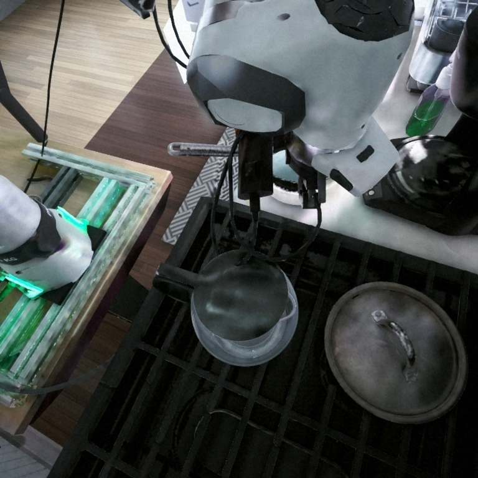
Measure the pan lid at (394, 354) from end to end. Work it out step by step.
Real size ≈ 19.3 cm
Edge pixels: (351, 398), (441, 308)
Apparent size = √((441 - 351)² + (398 - 308)²) = 127 px
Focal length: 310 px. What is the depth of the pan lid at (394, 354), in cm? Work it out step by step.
Distance from the camera = focal length · real size / apparent size = 310 · 19.3 / 127 = 47.1 cm
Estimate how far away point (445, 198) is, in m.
0.54
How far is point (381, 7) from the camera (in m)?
0.20
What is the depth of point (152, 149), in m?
1.98
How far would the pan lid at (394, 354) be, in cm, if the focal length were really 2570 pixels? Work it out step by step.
Distance from the camera = focal length · real size / apparent size = 2570 · 19.3 / 127 = 390.6 cm
